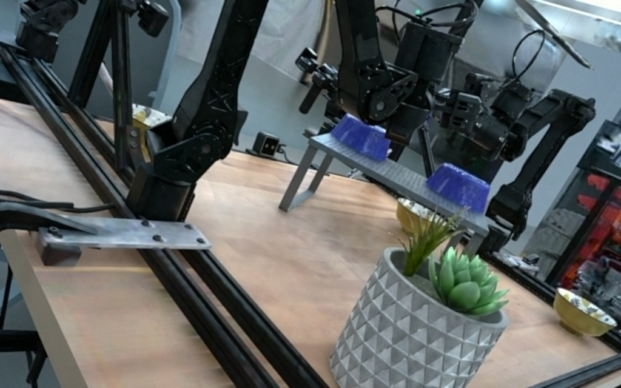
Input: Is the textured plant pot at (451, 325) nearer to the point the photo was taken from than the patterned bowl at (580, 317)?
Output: Yep
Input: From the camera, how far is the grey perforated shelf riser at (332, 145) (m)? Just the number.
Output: 0.904
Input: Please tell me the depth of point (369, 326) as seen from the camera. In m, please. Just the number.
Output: 0.491
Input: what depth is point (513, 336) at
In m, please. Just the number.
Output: 0.862
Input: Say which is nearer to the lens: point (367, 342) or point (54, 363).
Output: point (54, 363)
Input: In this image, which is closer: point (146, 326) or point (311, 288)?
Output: point (146, 326)
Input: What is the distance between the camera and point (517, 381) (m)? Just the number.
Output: 0.707
